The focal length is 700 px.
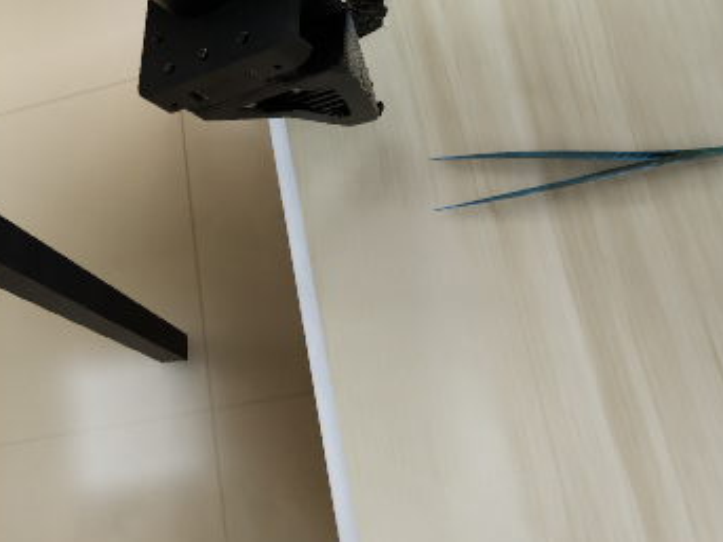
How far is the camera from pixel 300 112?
285mm

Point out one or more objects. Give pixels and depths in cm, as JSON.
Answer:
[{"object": "tweezers", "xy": [662, 161], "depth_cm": 32.1}]

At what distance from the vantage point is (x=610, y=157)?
325 mm

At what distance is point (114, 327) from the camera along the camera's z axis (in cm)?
79.4

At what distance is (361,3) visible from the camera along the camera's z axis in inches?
11.85

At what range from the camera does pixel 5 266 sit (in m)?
0.550

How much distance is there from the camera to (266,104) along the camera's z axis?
0.273 metres
